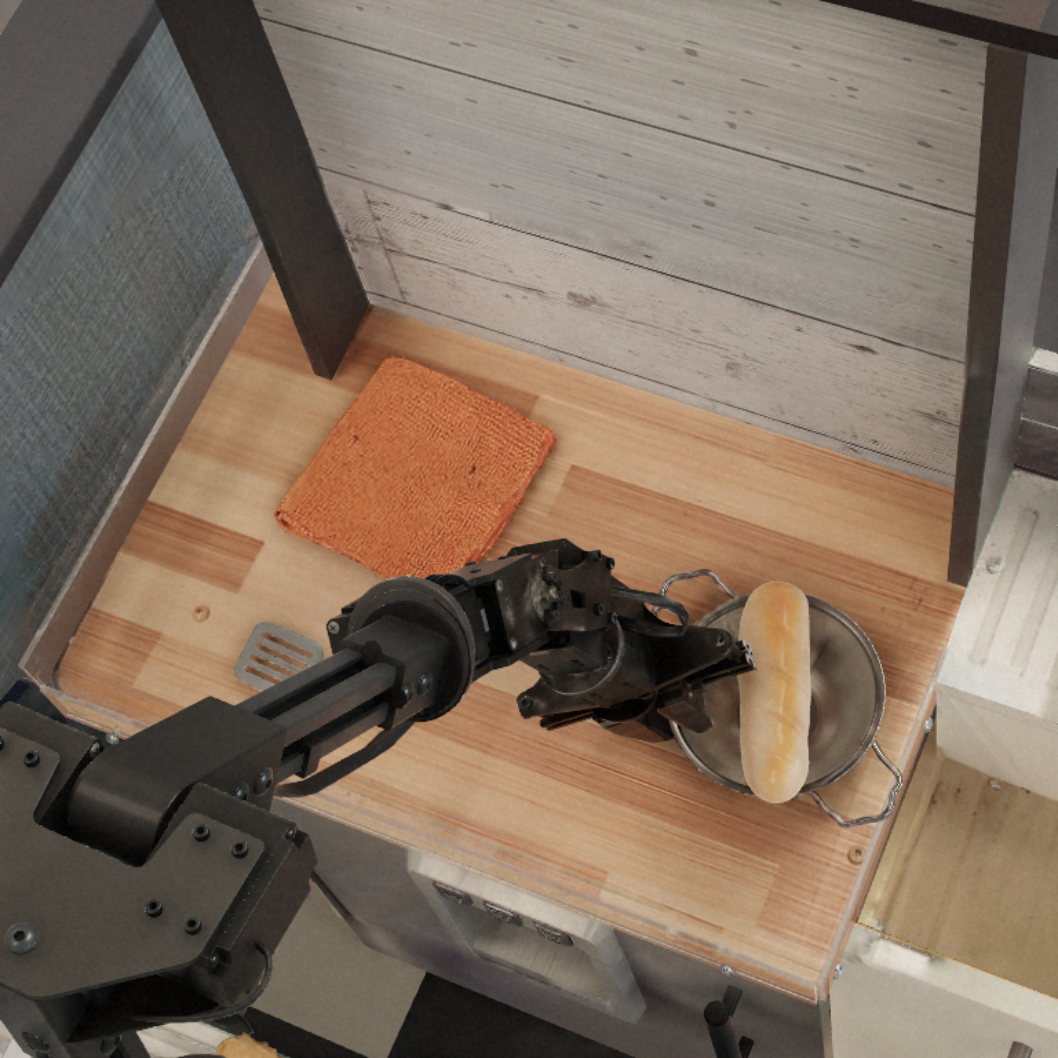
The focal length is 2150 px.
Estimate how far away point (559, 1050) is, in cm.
144.8
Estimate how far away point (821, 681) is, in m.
0.977
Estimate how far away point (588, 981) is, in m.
1.212
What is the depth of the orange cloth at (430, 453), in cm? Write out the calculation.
Real span: about 10.7 cm
Endpoints: (362, 565), (471, 387)
Span in the image = sqrt((471 - 362)^2 + (565 - 387)^2) = 209 px
Distance = focal length * real span / span in the image = 2150 * 10.7 / 209 = 110.1 cm
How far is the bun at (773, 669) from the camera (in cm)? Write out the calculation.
Real span: about 10.0 cm
Endpoints: (771, 581), (777, 803)
Span in the image = sqrt((777 - 771)^2 + (803 - 581)^2) = 222 px
Distance = focal length * real span / span in the image = 2150 * 10.0 / 222 = 96.8 cm
